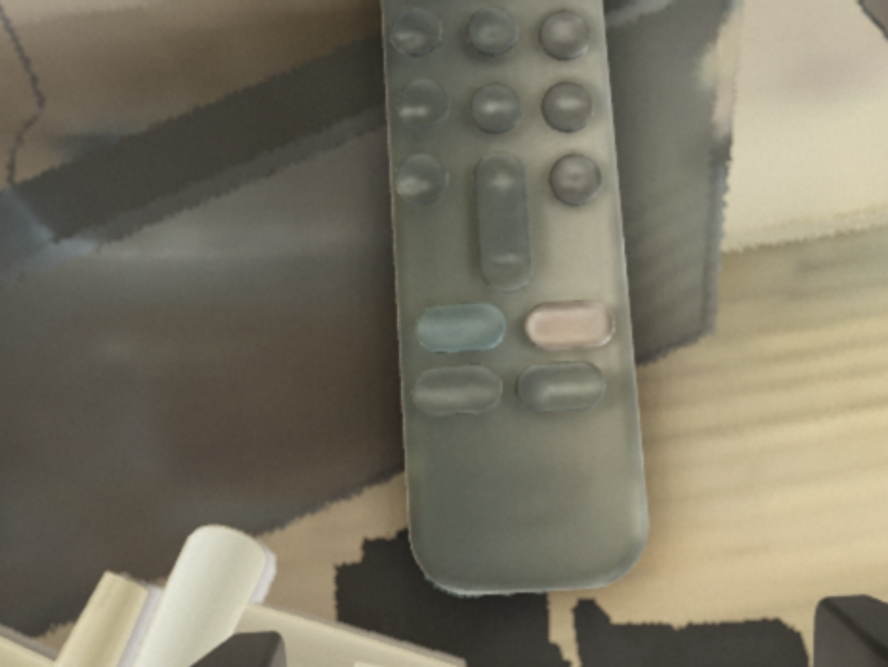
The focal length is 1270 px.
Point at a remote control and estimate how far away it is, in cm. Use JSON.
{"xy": [535, 182], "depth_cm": 19.2}
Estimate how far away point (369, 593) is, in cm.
20.0
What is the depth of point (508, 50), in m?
0.196
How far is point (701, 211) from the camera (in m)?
0.212
